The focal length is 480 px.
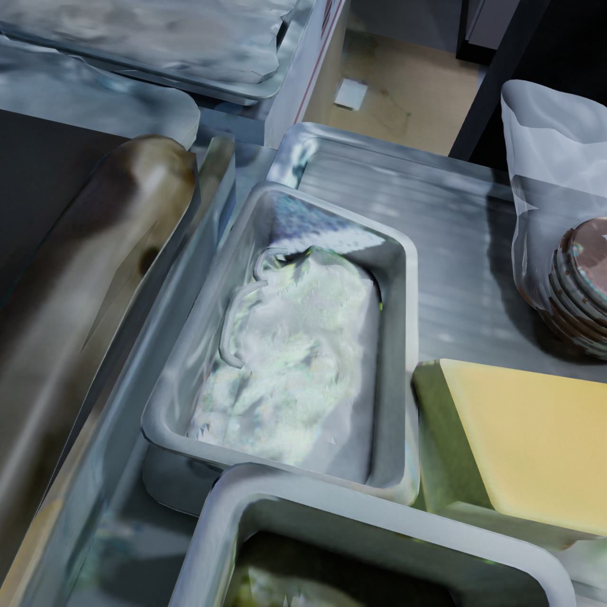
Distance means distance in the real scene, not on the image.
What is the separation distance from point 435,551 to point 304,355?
145 millimetres

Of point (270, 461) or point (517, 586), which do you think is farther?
point (270, 461)

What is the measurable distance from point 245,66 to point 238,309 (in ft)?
0.807

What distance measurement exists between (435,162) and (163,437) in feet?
1.234

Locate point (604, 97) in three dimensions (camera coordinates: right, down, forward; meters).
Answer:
(0.362, -0.247, 0.578)

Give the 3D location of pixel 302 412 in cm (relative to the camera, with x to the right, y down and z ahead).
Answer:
(-0.1, 6.9, 30.3)

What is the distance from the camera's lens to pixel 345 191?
46.3 centimetres

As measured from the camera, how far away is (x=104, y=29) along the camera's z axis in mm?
469

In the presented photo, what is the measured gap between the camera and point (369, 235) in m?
0.364

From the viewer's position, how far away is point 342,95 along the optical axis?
1.765 meters

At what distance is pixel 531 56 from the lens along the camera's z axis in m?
0.558

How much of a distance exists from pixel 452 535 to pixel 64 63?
15.88 inches

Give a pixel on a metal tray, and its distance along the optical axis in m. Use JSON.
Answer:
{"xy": [287, 53], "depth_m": 0.482}

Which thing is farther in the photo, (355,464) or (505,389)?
(355,464)

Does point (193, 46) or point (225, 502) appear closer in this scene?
point (225, 502)

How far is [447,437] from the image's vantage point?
0.247m

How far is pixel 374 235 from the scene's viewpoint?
0.362m

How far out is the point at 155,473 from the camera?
0.982 ft
